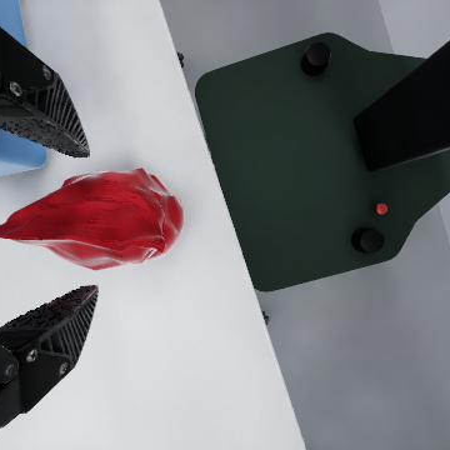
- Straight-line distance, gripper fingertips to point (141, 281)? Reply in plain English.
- The straight-line distance between the gripper tips and point (141, 281) is 7.9cm.
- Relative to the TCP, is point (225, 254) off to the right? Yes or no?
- yes
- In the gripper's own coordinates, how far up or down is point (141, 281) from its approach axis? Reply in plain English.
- The gripper's vertical error to point (141, 281), expressed in its own frame, is 5.7cm down.
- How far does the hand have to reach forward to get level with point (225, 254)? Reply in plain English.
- Ignoring sideways offset, point (225, 254) is ahead of the fingertips along the gripper's pointing direction by 5.4cm.
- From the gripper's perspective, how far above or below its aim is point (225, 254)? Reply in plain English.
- The TCP, moving up or down in the tool frame to center on point (225, 254), needs to go 3.1cm down.
